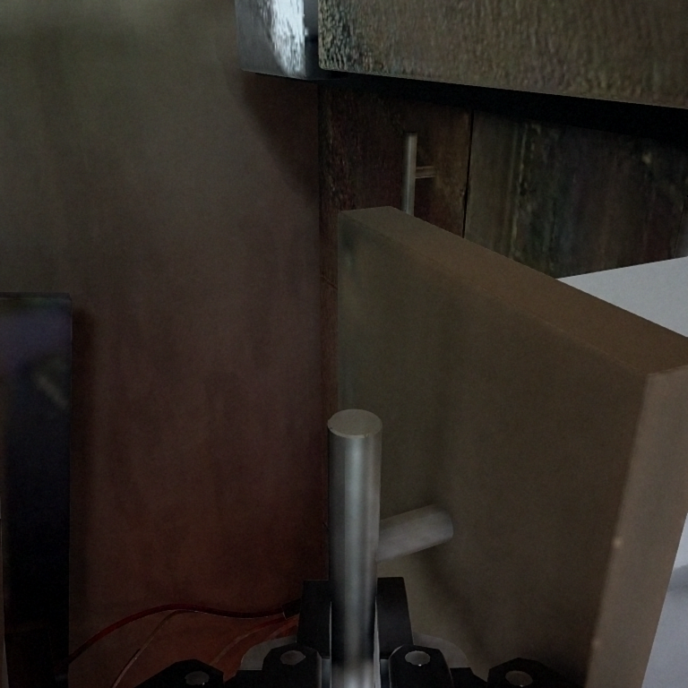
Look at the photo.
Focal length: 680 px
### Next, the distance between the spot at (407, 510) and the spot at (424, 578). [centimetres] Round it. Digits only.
2

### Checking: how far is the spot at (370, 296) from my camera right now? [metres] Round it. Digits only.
0.19

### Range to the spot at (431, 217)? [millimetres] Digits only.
631

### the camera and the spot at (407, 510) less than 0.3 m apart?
Yes

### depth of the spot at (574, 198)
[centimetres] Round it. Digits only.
46

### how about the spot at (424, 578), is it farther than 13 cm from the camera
Yes

